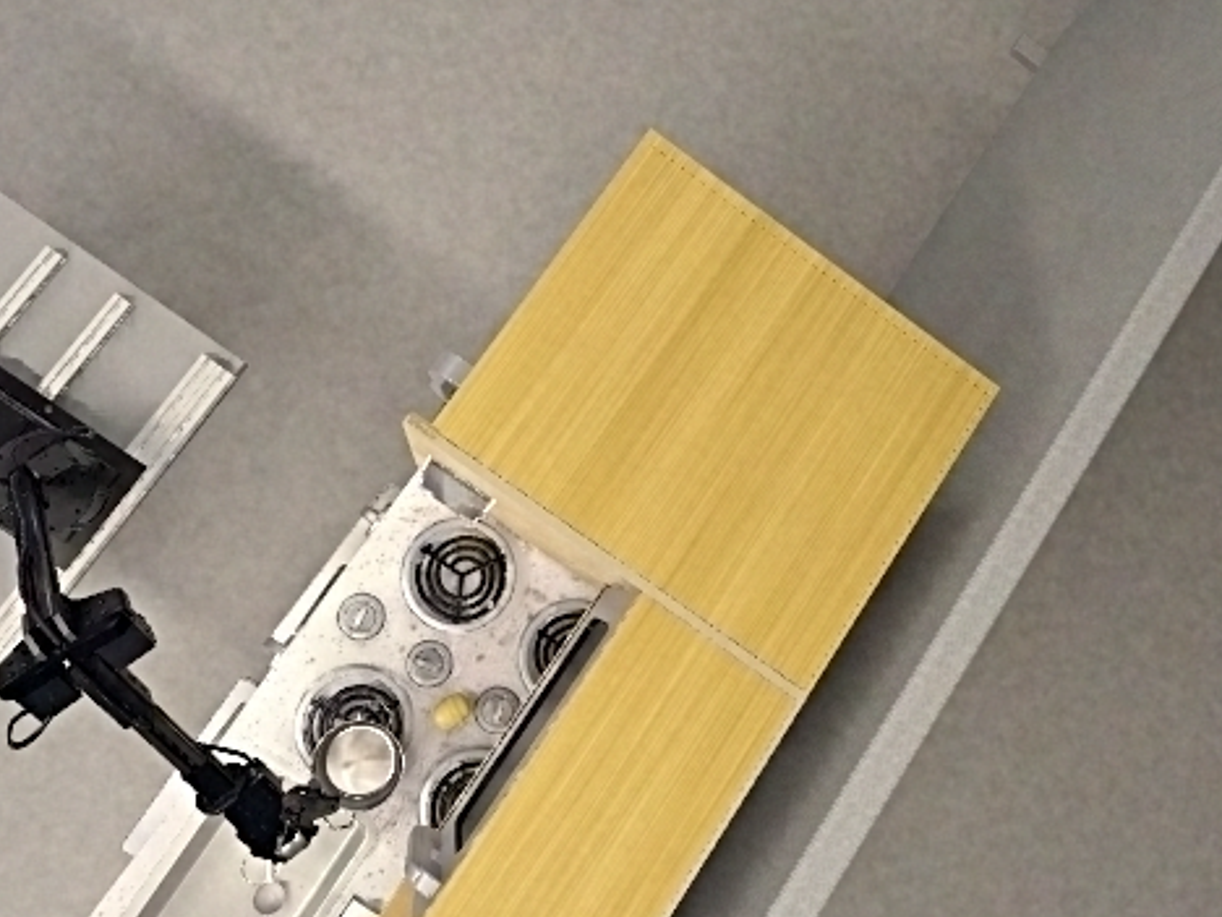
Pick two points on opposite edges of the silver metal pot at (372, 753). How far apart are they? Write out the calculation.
True span ≈ 9.8 cm
Opposite edges: (331, 730), (383, 801)
Span in pixels = sqrt((383 - 331)^2 + (801 - 730)^2) = 88 px
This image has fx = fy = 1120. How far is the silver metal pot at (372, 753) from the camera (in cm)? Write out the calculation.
Distance = focal length * true span / span in pixels = 1120 * 9.8 / 88 = 124.7 cm
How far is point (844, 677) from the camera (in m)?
1.088
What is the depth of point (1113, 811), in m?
2.059
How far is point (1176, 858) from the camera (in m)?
2.070
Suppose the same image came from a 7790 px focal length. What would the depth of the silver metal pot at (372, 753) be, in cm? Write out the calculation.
Distance = focal length * true span / span in pixels = 7790 * 9.8 / 88 = 867.5 cm
